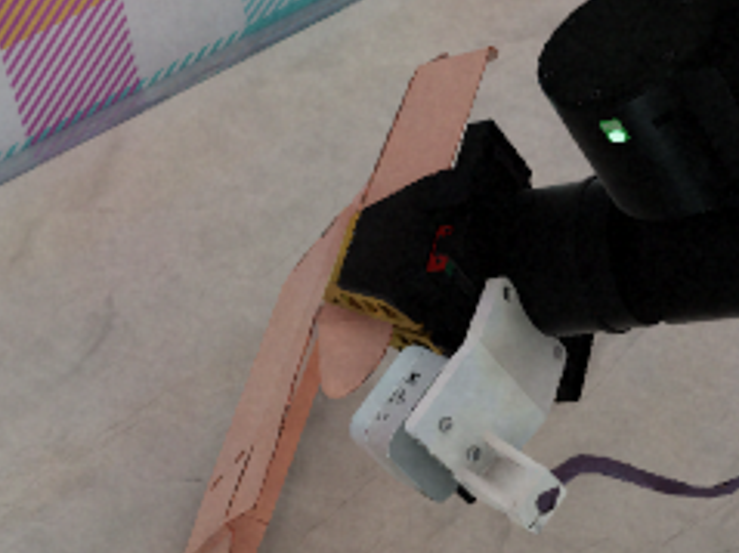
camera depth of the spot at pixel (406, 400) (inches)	20.9
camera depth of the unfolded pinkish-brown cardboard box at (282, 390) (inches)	29.3
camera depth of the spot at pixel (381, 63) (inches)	41.7
